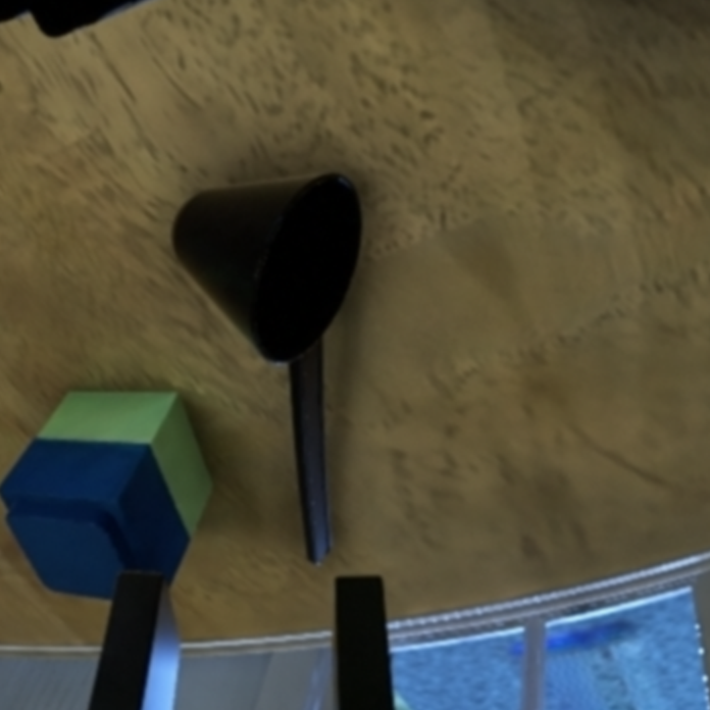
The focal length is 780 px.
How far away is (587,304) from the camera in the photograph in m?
0.15

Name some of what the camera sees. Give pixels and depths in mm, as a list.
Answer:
- blue block (106, 508): 156 mm

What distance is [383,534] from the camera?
0.665ft

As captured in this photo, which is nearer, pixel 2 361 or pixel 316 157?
pixel 316 157

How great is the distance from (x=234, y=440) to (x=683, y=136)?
0.407 feet

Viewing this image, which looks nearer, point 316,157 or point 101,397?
point 316,157

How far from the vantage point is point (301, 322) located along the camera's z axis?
152 millimetres

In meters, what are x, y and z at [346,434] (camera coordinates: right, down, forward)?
(-0.002, 0.019, 0.184)

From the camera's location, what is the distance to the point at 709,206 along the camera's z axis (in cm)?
13.8

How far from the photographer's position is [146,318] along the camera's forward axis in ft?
0.57

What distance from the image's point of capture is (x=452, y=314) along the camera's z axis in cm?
16.1

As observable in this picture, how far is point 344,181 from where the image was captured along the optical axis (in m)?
0.14

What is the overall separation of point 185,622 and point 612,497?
0.468ft

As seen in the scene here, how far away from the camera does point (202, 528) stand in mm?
214

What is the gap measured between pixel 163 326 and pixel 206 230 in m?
0.05

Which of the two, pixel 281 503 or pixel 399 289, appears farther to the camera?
pixel 281 503

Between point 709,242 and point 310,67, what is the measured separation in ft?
0.28

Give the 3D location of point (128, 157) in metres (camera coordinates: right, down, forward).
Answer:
(-0.047, -0.040, 0.151)
